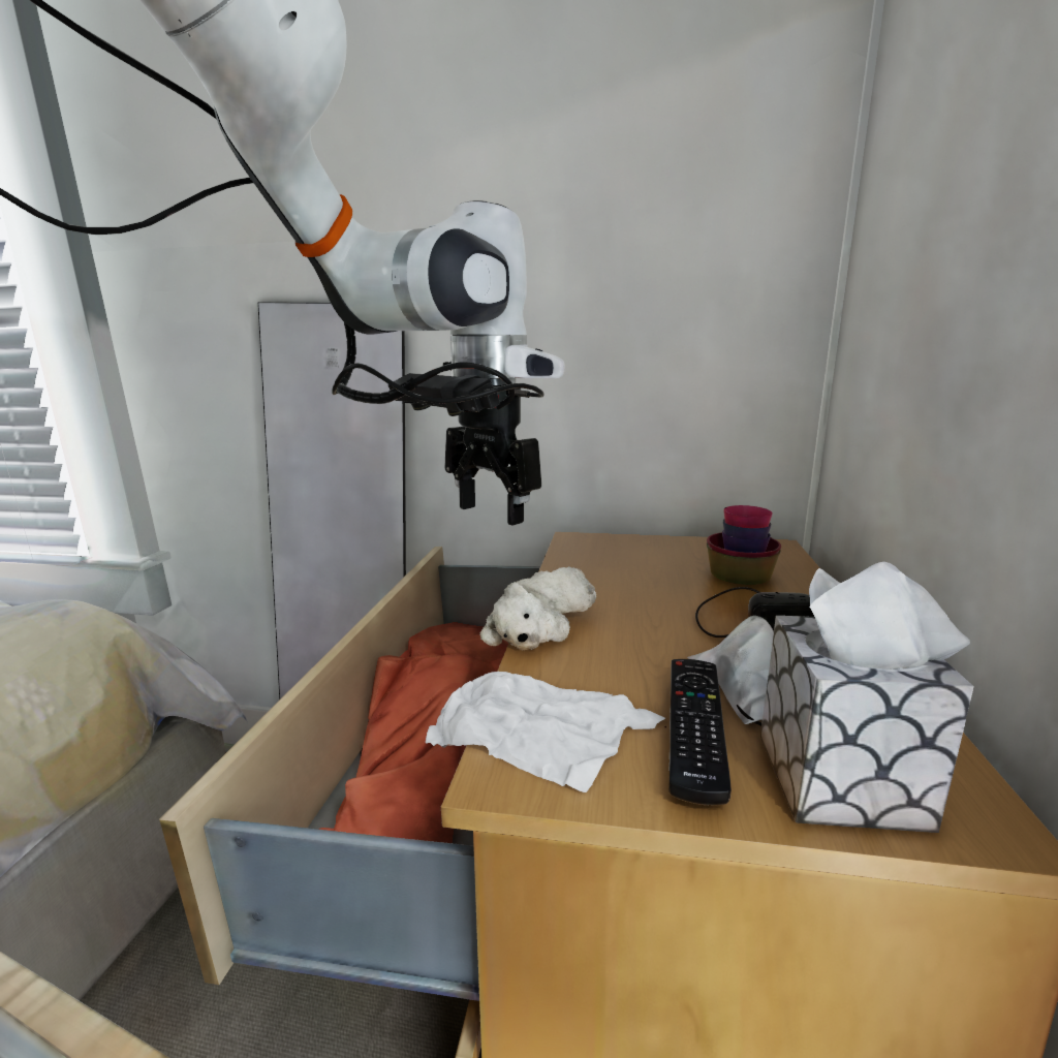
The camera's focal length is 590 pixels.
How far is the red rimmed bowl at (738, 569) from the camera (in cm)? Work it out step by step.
Real size ≈ 9.9 cm
Opposite edges: (710, 562), (773, 568)
Size in pixels = √((773 - 710)² + (568 - 562)²) = 63 px
Depth = focal length · real size / size in pixels = 590 · 9.9 / 63 = 92.7 cm
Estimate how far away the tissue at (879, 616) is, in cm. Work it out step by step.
Real size ≈ 9.9 cm
Opposite edges: (817, 623), (943, 610)
Size in pixels = √((943 - 817)² + (623 - 610)²) = 127 px
Depth = focal length · real size / size in pixels = 590 · 9.9 / 127 = 46.0 cm
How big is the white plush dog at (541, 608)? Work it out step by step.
Real size ≈ 16.4 cm
Opposite edges: (485, 623), (596, 594)
Size in pixels = √((596 - 485)² + (623 - 594)²) = 115 px
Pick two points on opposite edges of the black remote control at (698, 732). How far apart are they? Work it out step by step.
Real size ≈ 5.1 cm
Opposite edges: (669, 732), (724, 732)
Size in pixels = 724 - 669 = 55 px
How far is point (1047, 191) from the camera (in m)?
0.546
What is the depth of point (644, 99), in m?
1.075
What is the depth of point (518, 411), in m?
0.695
